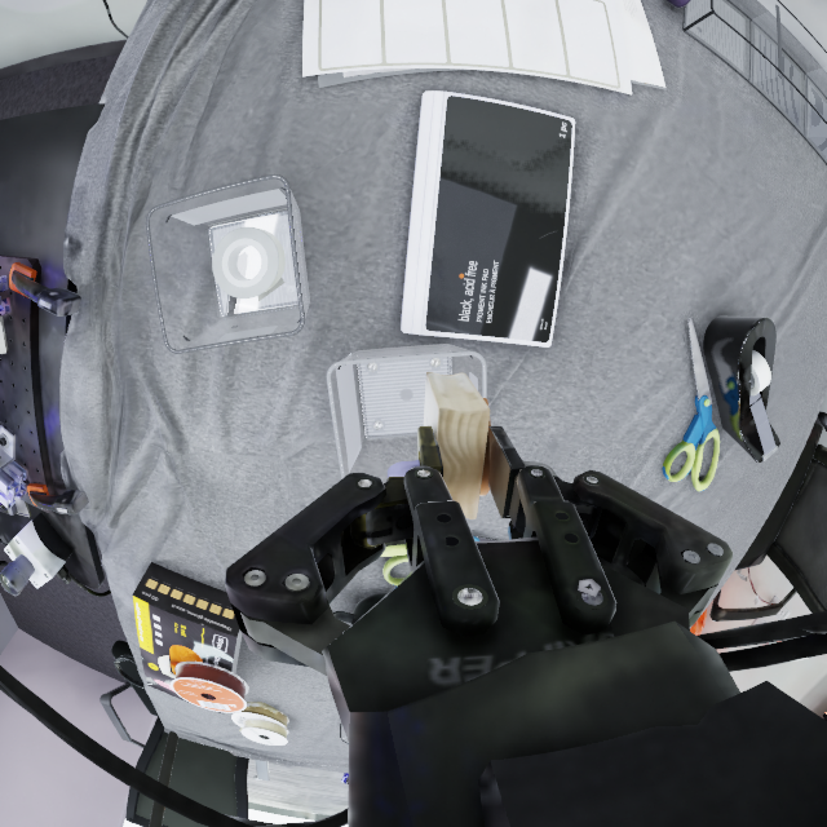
Say the move that gets the fingers lined up with the black tape dispenser @ (x=728, y=350).
27.4 centimeters to the right, 2.3 centimeters up

Left or right of the claw is the white tape roll @ (x=252, y=286)?
left

The clear box @ (x=188, y=251), relative to the gripper: left side or right side?
left

What is the depth gap between the gripper fingertips and the white tape roll @ (x=252, y=286), along the approach direction only?
13.8 centimeters

Tell me whether the clear box @ (x=188, y=251) is above or below the gripper axis in the wrist view, and how far.
9.5 centimeters up

Distance of the clear box @ (x=188, y=251) from the lens?
24.8 centimeters

